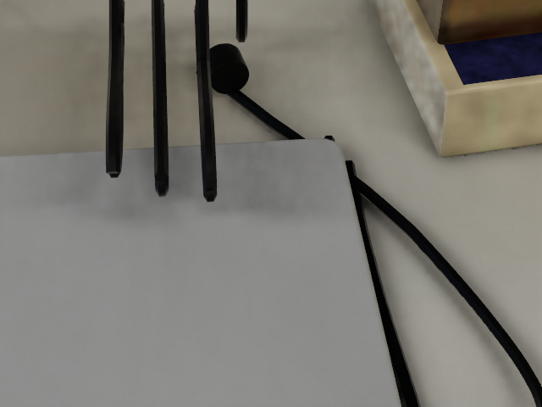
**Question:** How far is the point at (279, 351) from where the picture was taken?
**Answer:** about 768mm

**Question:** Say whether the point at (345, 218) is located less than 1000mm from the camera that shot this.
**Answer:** yes

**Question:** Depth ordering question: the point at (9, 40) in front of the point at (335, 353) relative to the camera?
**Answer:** no

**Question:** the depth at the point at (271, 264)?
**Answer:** about 807mm

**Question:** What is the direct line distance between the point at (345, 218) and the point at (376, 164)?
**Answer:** about 60mm

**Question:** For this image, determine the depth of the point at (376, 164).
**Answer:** about 882mm

